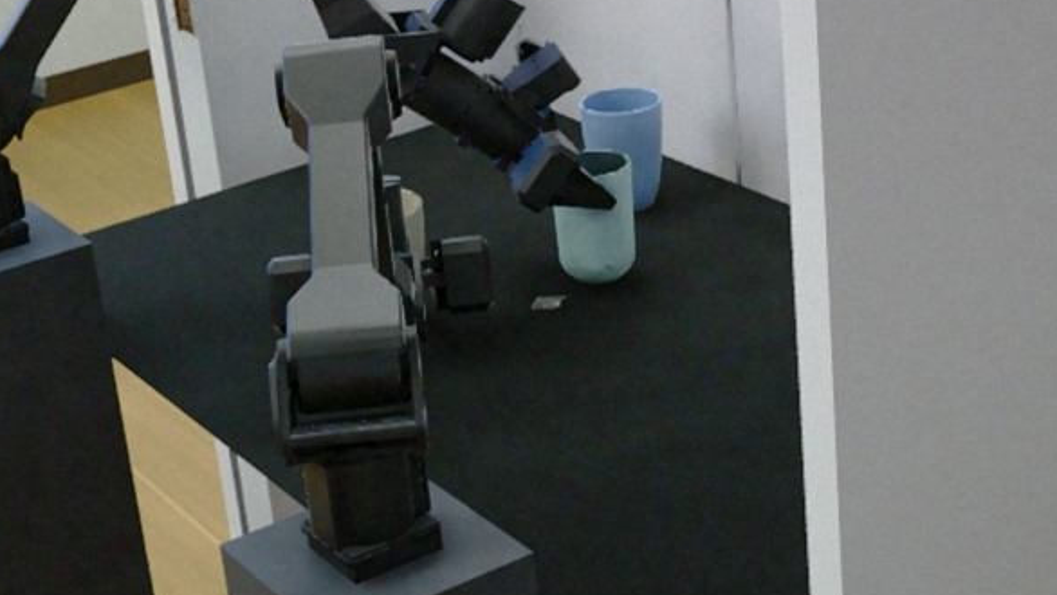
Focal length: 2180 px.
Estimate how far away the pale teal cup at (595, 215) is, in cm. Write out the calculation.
Real span ≈ 6.8 cm
Endpoints: (555, 218), (632, 214)
Apparent span = √((632 − 555)² + (218 − 214)²) = 77 px
Depth = focal length × real span / apparent span = 2180 × 6.8 / 77 = 192.5 cm
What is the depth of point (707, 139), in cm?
217.1
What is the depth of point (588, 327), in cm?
186.9
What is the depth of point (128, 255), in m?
2.128
